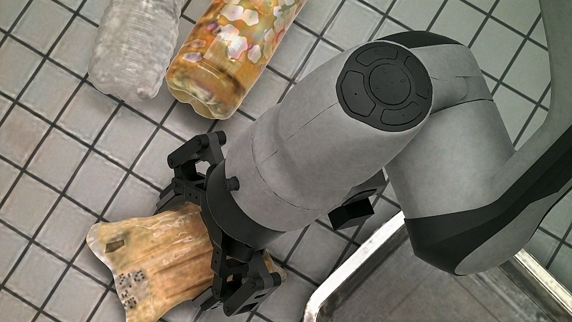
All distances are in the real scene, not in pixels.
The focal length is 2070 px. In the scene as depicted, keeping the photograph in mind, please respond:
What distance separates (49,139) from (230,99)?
0.538 ft

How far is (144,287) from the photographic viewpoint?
67.37 inches

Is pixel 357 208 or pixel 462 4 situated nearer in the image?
pixel 357 208

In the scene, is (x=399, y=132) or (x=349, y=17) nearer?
(x=399, y=132)

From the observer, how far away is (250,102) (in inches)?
70.23

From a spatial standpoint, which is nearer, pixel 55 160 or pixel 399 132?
pixel 399 132

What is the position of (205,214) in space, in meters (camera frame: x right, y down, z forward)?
(-0.065, 0.044, 1.675)

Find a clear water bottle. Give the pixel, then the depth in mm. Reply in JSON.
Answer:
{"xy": [151, 31], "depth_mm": 1731}

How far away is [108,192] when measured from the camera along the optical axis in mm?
1759

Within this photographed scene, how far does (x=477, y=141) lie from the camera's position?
1.522 meters

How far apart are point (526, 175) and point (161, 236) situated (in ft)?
1.240

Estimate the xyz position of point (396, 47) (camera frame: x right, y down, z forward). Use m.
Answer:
(0.079, -0.081, 1.480)

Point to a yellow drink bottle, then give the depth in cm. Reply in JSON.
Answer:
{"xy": [217, 47], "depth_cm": 172.3}

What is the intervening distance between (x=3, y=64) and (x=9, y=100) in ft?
0.111

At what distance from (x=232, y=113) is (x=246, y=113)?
0.115 ft

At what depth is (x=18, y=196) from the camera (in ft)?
5.759

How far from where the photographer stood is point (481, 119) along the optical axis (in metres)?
1.532

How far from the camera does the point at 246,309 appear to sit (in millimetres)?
1676

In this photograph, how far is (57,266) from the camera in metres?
1.740
